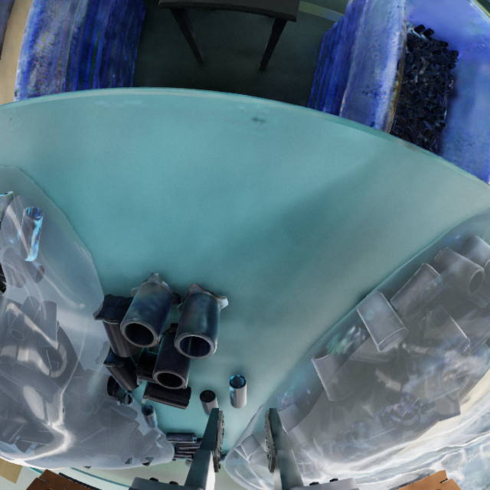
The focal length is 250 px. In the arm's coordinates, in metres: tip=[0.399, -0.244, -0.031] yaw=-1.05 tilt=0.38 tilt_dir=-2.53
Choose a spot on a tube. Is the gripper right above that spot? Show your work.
Tube: at (192, 437)
Where the gripper would land: (242, 370)
Gap right in the picture ≈ -0.053 m
Gap up in the picture ≈ -0.116 m
Picture right, in the arm's axes = (cos(yaw), sin(yaw)) = (cos(-1.05), sin(-1.05)) = (0.498, -0.867)
Picture up, in the arm's axes = (-sin(yaw), cos(yaw)) = (0.867, 0.498)
Move = gap right * picture right + gap up * picture up = -0.053 * (0.498, -0.867) + (-0.116) * (0.867, 0.498) = (-0.127, -0.012) m
Goal = tip + move = (0.399, -0.244) + (-0.127, -0.012) = (0.272, -0.256) m
Distance to move = sqrt((-0.127)^2 + (-0.012)^2) = 0.128 m
Lined up (within 0.02 m)? 0.128 >= 0.02, so no
